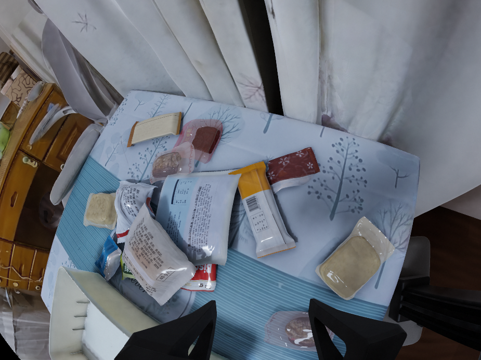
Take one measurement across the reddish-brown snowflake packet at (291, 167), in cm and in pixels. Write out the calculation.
Physical span ≈ 5.0 cm
Edge pixels: (287, 154), (297, 185)
Span in pixels = √((297 - 287)² + (185 - 154)²) = 33 px
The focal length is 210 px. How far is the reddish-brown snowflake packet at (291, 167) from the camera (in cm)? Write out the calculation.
Depth = focal length · physical span / span in pixels = 210 · 5.0 / 33 = 31.8 cm
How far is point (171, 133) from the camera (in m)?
0.375
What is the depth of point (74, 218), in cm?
35.8
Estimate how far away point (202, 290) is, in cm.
25.7
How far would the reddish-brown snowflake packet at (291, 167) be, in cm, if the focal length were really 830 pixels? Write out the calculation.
Depth = focal length · physical span / span in pixels = 830 · 5.0 / 33 = 125.8 cm
